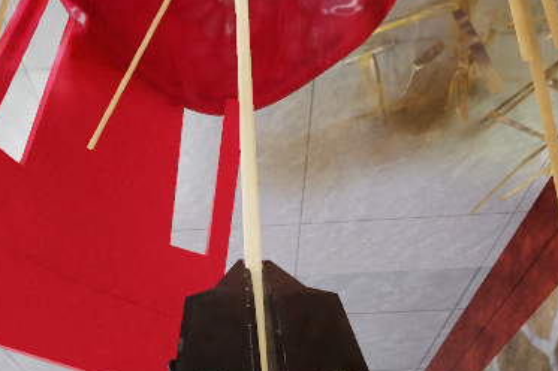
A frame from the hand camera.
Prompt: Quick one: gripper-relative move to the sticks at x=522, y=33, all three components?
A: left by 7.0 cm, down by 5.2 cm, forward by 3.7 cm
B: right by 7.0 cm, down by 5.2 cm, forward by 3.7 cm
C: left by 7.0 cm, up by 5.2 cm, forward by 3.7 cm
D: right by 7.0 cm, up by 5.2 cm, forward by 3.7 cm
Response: D: right by 7.0 cm, up by 5.2 cm, forward by 3.7 cm

